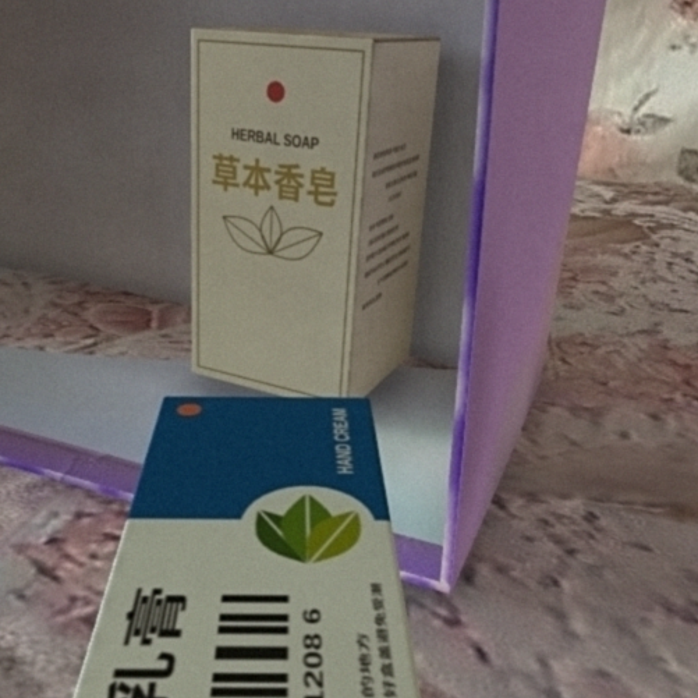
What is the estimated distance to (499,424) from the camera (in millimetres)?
198

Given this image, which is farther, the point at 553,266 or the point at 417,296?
the point at 417,296

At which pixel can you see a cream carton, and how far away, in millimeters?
(289, 296), 225 millimeters

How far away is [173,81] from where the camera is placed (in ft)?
0.952

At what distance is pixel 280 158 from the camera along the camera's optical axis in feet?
0.697

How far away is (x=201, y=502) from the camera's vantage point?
102 millimetres

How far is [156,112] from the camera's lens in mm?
296

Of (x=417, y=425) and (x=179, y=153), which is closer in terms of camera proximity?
(x=417, y=425)

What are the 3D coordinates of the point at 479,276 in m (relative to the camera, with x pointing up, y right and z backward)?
(0.013, 0.023, -0.150)

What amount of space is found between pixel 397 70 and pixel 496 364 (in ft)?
0.268

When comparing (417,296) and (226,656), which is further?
(417,296)

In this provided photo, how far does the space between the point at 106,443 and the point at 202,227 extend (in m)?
0.064

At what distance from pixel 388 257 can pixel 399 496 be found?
0.068 m

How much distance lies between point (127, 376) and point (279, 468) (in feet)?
0.530

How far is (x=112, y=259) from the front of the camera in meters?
0.323

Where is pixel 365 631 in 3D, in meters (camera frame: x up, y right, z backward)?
(-0.028, 0.002, -0.084)

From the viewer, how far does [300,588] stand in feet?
0.292

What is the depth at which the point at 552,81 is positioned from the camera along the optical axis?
0.185m
